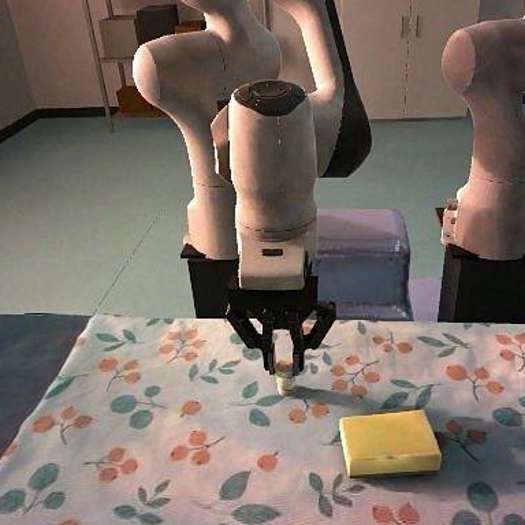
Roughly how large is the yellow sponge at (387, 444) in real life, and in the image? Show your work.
True span ~ 10.2 cm
Edge pixels: (343, 449), (435, 440)
Span in pixels = sqrt((435 - 343)**2 + (449 - 440)**2) = 92 px
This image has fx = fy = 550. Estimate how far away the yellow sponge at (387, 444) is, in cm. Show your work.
Depth = focal length * true span / span in pixels = 550 * 10.2 / 92 = 61.0 cm
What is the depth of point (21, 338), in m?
0.850
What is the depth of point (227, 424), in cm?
67.8
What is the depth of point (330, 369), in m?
0.752
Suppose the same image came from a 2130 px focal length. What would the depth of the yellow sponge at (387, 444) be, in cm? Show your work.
Depth = focal length * true span / span in pixels = 2130 * 10.2 / 92 = 236.2 cm
